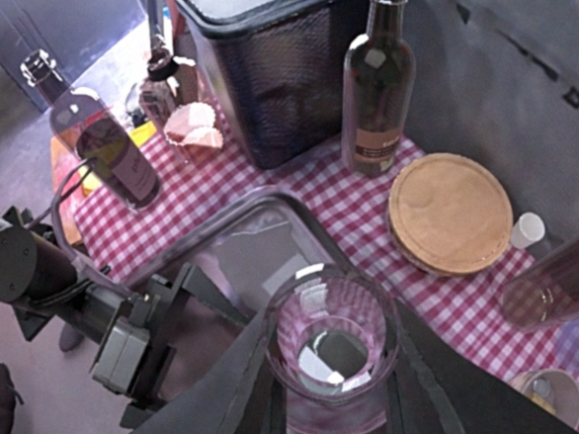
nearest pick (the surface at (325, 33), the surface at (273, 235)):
surface at (325, 33)
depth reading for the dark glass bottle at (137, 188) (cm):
44.9
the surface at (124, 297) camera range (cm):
21.5
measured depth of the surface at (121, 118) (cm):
93.1
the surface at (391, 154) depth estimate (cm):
43.3
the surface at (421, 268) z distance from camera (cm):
40.4
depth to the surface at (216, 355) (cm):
39.4
